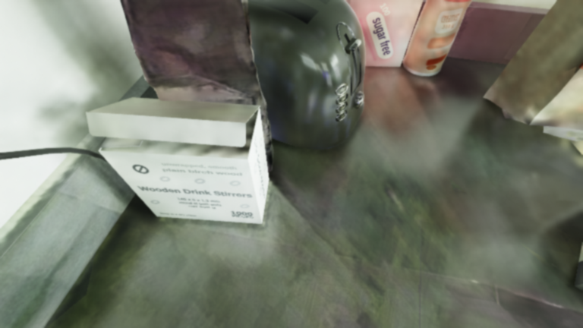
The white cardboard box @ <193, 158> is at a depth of 26.7 cm.
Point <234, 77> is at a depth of 28.3 cm.
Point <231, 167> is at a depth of 27.4 cm.
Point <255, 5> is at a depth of 34.4 cm.
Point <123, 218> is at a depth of 38.3 cm.
